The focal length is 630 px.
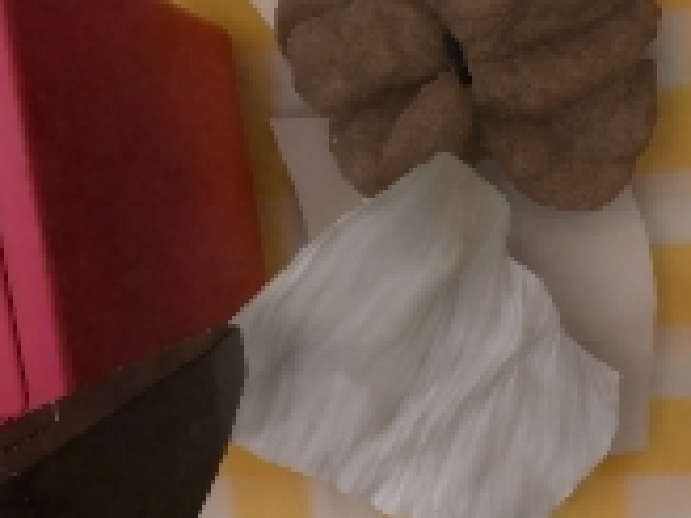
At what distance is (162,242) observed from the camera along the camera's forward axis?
0.18m

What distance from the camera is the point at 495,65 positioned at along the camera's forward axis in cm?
16.9

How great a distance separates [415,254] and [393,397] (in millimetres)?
50

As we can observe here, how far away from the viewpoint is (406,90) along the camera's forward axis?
0.566 feet

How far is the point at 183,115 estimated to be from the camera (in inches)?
7.68

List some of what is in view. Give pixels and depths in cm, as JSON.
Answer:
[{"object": "red square tub", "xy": [162, 221], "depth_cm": 18.0}, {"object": "white crinkled cloth", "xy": [368, 381], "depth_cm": 19.0}]

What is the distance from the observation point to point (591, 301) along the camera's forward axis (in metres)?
0.21

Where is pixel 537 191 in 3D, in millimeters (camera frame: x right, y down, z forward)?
(64, -23, 188)

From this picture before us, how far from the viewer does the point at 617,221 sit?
203mm

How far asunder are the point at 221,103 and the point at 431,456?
5.44 inches

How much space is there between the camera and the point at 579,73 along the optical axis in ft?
0.56

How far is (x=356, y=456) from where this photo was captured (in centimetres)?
20.7

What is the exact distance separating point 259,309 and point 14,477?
0.352ft

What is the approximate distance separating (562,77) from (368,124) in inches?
2.30

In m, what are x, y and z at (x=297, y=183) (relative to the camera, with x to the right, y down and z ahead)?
(-0.012, -0.030, 0.230)
